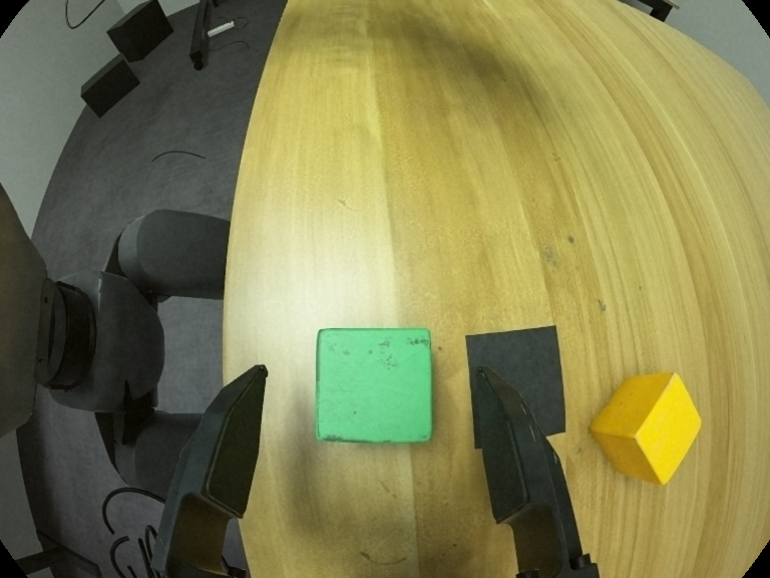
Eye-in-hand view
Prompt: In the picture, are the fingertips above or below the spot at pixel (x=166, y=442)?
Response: above

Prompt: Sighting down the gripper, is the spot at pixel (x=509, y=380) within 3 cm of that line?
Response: no

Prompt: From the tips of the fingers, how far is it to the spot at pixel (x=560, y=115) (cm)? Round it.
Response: about 23 cm

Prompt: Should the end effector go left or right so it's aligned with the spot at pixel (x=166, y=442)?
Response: left

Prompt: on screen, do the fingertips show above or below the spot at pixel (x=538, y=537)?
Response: above

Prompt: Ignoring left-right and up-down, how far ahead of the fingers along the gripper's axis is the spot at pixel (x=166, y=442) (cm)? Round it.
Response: about 2 cm

